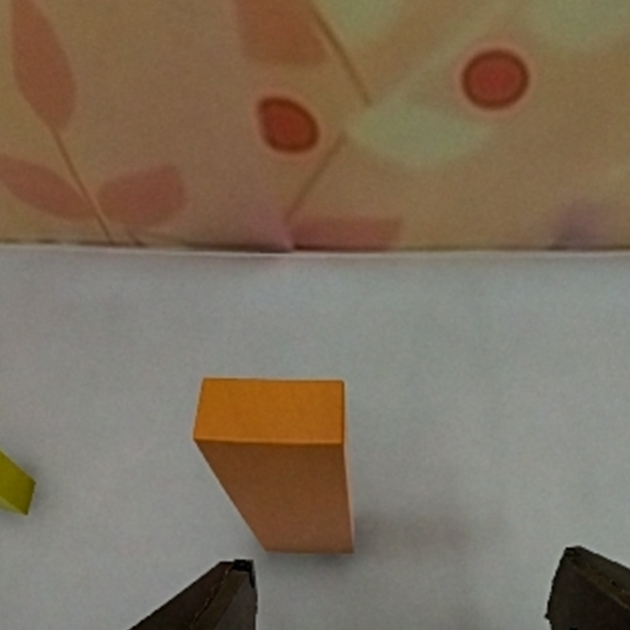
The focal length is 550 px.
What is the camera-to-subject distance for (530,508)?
0.566ft

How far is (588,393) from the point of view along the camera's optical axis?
19.7 centimetres

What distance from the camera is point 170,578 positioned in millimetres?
167

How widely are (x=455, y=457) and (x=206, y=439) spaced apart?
0.372ft

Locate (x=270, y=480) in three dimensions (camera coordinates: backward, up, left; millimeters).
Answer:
(-117, -36, 10)

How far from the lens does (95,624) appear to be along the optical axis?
157mm

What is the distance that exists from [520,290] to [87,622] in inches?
8.47

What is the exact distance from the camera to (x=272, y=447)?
10.3 centimetres

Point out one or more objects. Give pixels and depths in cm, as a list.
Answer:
- orange block (288,508): 13.2 cm

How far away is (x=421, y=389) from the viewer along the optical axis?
20.7 centimetres

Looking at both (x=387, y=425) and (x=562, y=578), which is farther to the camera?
(x=387, y=425)

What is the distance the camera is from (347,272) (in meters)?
0.247

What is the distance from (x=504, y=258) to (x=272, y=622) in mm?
182

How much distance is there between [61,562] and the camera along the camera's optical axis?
170 millimetres

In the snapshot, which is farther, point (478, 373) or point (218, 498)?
point (478, 373)

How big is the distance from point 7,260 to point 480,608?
26.9 cm

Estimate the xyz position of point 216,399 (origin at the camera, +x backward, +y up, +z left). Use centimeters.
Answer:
(-10.8, -1.7, 1.9)
